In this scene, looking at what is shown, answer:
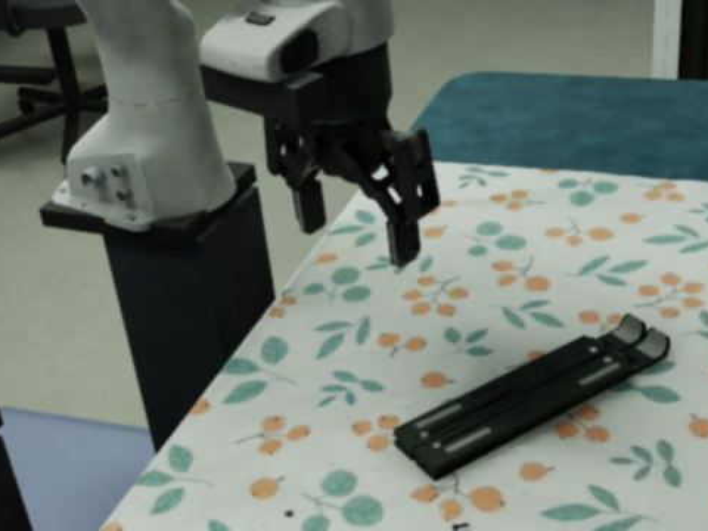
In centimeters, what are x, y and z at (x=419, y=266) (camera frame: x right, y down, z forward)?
(7.1, 0.1, 123.1)

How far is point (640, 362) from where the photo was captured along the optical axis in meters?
1.039

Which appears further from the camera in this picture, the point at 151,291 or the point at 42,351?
the point at 42,351

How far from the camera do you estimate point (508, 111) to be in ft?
5.106

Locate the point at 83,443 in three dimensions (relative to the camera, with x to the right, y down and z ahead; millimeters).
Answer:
(-386, 254, 1650)

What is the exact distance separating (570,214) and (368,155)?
22.42 inches

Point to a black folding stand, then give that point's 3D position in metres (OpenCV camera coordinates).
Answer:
(537, 401), at (0.159, 0.118, 0.989)

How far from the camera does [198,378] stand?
1.451 metres

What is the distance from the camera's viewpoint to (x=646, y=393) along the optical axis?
1010 mm

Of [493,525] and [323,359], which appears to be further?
[323,359]

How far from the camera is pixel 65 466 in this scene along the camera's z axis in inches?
63.34

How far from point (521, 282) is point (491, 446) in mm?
267

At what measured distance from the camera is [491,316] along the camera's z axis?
113.6cm

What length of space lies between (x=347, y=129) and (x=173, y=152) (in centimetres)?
56.8

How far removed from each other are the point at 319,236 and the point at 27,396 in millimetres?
804

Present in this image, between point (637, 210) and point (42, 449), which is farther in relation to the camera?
point (42, 449)

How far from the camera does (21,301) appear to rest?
105.10 inches

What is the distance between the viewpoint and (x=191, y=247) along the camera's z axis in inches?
52.71
